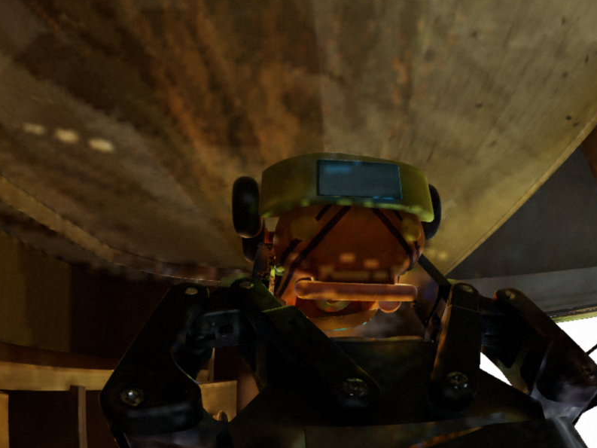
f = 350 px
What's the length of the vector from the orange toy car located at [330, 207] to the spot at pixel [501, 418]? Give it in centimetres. ~9 cm.
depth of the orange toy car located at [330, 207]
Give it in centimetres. ~13 cm.
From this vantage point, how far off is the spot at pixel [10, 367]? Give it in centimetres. ~13 cm.
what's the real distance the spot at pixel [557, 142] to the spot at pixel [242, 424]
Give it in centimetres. ~25 cm.
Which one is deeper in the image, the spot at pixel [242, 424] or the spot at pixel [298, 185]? The spot at pixel [298, 185].
